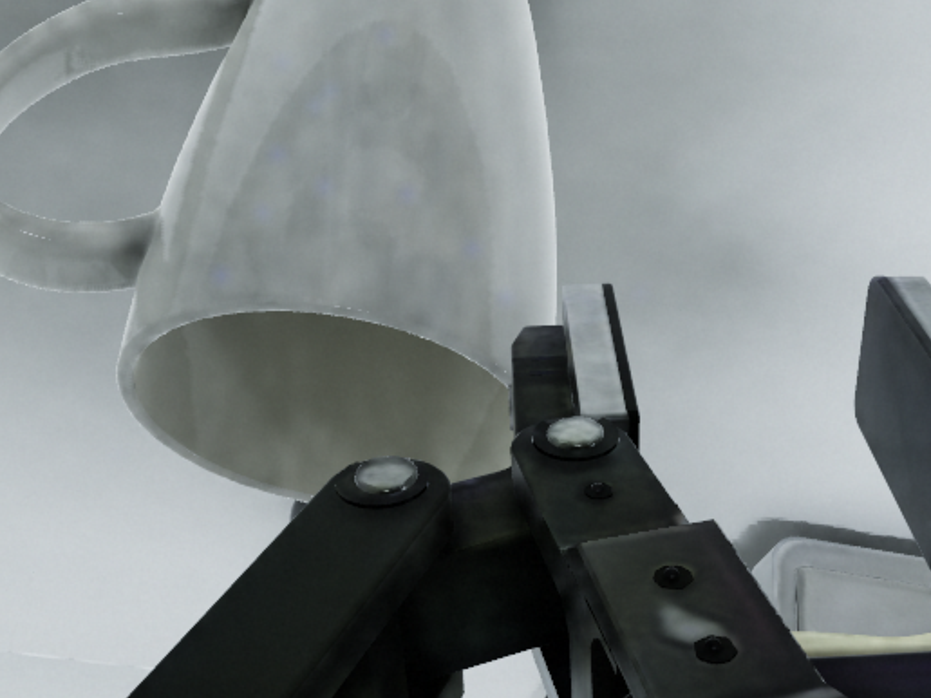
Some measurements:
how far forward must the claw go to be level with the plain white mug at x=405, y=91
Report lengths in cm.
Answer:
5.5
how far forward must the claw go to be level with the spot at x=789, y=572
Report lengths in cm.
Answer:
20.7
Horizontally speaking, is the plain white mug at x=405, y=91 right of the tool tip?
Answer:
no
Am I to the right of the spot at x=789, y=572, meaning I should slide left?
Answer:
no
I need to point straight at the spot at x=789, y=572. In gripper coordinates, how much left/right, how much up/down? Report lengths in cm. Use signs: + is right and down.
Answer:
[6.4, 19.1]
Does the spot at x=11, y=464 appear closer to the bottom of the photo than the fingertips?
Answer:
yes
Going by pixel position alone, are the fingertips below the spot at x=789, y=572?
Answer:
no
